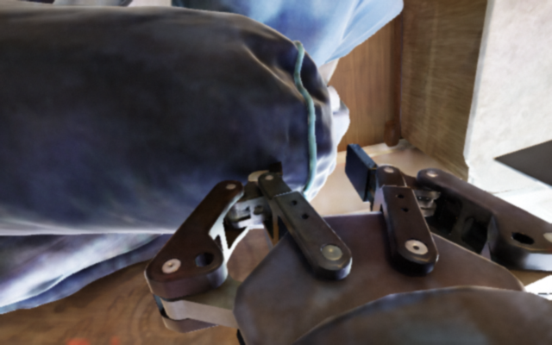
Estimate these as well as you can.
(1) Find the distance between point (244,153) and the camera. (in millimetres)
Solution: Roughly 136 millimetres from the viewpoint.
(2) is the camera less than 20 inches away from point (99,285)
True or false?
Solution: True.
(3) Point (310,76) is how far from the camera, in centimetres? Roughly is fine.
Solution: I'd estimate 18 centimetres.
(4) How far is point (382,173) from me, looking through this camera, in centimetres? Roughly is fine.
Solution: Close to 12 centimetres.
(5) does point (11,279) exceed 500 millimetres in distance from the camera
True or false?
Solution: False.
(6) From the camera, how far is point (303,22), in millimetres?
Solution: The depth is 247 millimetres.
